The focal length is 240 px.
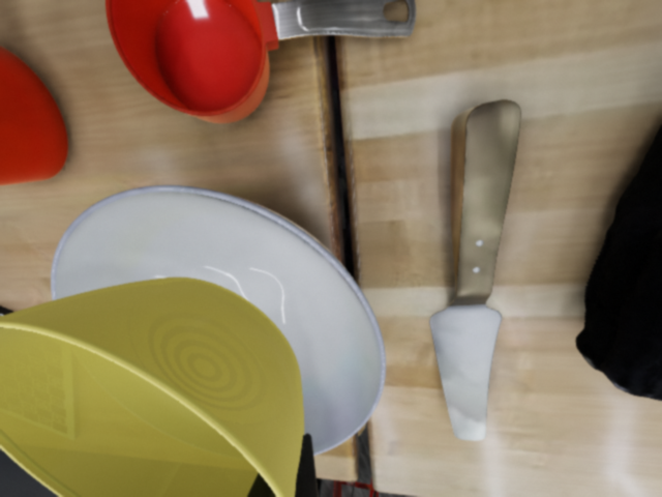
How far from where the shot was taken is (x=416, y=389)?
21.7cm

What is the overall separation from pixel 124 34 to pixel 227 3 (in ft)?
0.172

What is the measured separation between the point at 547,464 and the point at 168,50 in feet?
1.454

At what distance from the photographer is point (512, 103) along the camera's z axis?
0.110 metres

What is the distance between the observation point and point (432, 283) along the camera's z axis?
0.175 meters

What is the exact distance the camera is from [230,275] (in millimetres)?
181

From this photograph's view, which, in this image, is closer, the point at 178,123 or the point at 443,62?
the point at 443,62

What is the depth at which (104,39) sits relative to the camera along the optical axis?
0.141 meters

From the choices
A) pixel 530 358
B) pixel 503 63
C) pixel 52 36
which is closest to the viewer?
pixel 503 63

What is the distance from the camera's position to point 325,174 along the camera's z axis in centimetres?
15.5

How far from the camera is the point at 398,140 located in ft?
0.467

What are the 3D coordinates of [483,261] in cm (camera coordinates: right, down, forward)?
(9.4, 0.8, 14.7)

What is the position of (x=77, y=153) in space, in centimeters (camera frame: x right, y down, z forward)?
(-18.2, -6.8, 17.1)

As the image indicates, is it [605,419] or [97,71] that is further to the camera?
[605,419]

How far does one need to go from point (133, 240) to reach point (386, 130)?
155 mm

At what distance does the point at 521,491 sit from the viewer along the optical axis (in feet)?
0.824

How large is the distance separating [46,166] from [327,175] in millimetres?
193

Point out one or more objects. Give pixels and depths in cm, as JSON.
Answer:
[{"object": "utensil", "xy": [465, 333], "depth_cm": 18.5}]
